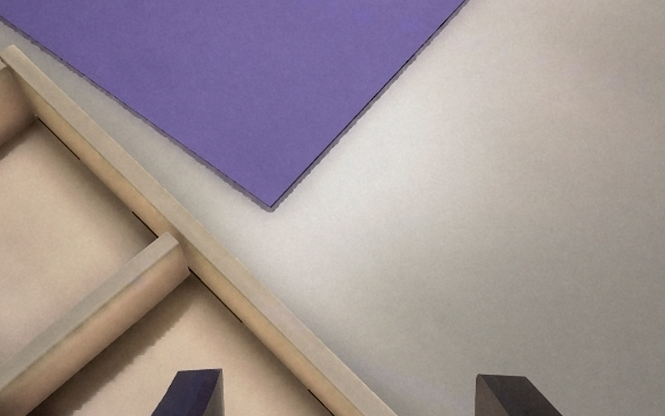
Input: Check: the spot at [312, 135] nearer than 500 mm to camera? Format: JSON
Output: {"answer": true}
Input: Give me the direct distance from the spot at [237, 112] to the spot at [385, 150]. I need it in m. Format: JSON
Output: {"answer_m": 0.056}
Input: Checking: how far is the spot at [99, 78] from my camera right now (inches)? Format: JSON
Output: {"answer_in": 9.2}
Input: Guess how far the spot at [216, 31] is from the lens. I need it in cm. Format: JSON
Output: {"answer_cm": 24.8}
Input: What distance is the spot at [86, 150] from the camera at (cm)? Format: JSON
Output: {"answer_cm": 19.7}
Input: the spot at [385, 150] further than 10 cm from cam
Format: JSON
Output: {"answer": true}
